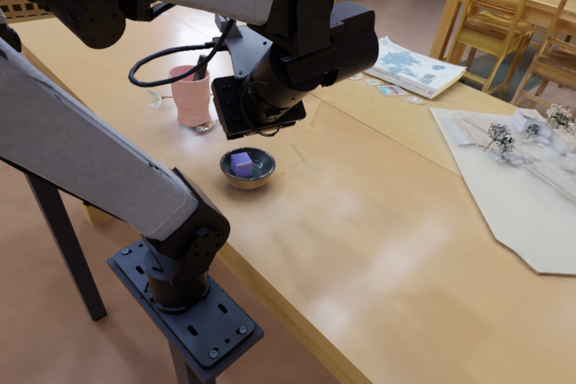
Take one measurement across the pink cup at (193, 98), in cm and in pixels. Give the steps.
Real span ~ 6.9 cm
Edges: (174, 101), (210, 97)
Apparent span = sqrt((210 - 174)**2 + (101 - 97)**2) = 36 px
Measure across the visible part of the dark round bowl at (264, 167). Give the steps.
Real span ~ 8.9 cm
Edges: (220, 167), (275, 167)
Apparent span = 275 - 220 = 55 px
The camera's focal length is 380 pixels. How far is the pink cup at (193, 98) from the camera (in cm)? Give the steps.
Distance = focal length * real span / apparent span = 380 * 6.9 / 36 = 72.8 cm
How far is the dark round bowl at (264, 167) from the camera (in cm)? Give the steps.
Distance = focal length * real span / apparent span = 380 * 8.9 / 55 = 61.5 cm
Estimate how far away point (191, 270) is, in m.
0.38
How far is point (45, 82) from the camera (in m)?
0.24
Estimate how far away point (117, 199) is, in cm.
30.4
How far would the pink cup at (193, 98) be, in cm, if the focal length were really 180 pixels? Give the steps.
Distance = focal length * real span / apparent span = 180 * 6.9 / 36 = 34.5 cm
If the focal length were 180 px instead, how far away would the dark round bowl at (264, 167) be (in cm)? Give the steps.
Distance = focal length * real span / apparent span = 180 * 8.9 / 55 = 29.1 cm
